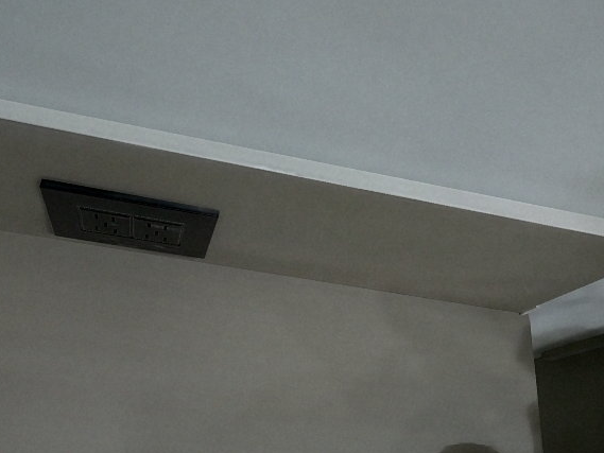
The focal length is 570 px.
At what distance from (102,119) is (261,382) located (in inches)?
10.22

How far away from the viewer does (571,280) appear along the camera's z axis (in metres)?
0.49

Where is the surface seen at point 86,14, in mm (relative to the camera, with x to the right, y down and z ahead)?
(-99, -97, 261)

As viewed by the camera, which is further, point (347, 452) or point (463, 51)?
point (347, 452)

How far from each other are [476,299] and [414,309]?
0.06 meters

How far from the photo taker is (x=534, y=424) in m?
0.54

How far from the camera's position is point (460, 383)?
1.753 ft

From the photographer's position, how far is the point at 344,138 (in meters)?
0.34

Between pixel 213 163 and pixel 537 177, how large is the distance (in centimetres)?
20.5

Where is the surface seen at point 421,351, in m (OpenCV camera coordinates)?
(0.112, 0.117, 0.537)

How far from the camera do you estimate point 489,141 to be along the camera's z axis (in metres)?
0.33

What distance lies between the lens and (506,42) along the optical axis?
0.26 meters

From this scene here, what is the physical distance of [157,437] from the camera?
1.471 ft

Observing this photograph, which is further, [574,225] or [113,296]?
[113,296]

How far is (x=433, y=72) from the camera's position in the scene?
11.10 inches

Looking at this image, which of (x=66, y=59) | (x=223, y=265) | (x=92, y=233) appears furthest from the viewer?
(x=223, y=265)

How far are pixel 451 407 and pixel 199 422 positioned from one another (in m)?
0.23
